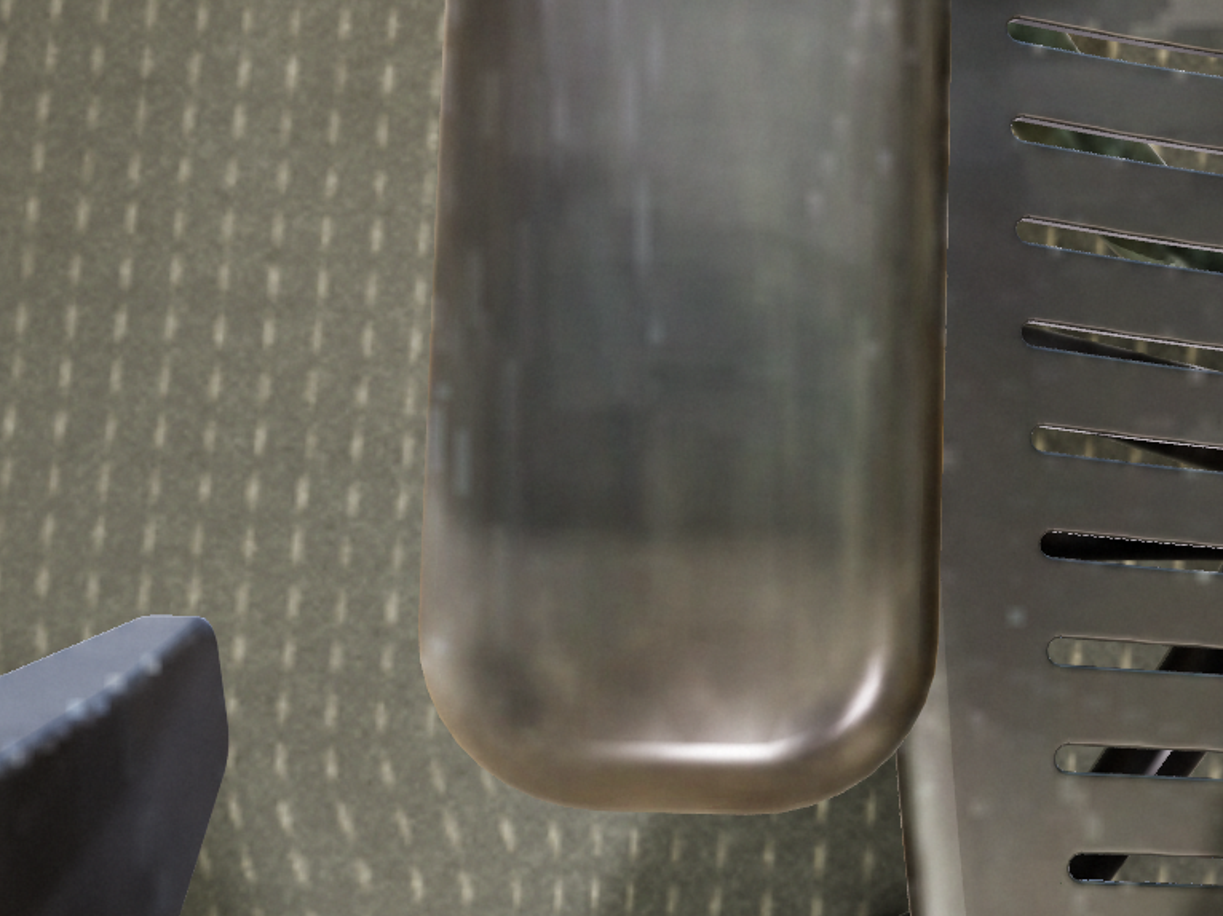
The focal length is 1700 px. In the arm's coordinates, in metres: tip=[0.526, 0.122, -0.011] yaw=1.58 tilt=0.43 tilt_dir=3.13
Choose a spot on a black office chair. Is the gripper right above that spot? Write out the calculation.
Black office chair: at (657, 72)
Going straight down, the gripper lands at: (847, 651)
Offset right in the picture ≈ -0.019 m
Offset up in the picture ≈ 0.056 m
Picture right, in the arm's axes = (cos(yaw), sin(yaw)) = (cos(1.58), sin(1.58)) = (-0.009, 1.000)
Picture up, in the arm's axes = (-sin(yaw), cos(yaw)) = (-1.000, -0.009)
Move = offset right × picture right + offset up × picture up = -0.019 × (-0.009, 1.000) + 0.056 × (-1.000, -0.009) = (-0.056, -0.020) m
Goal = tip + move = (0.526, 0.122) + (-0.056, -0.020) = (0.470, 0.102) m
Length of the move = √((-0.056)² + (-0.020)²) = 0.059 m
Lined up (within 0.02 m)? 0.059 ≥ 0.02, so no
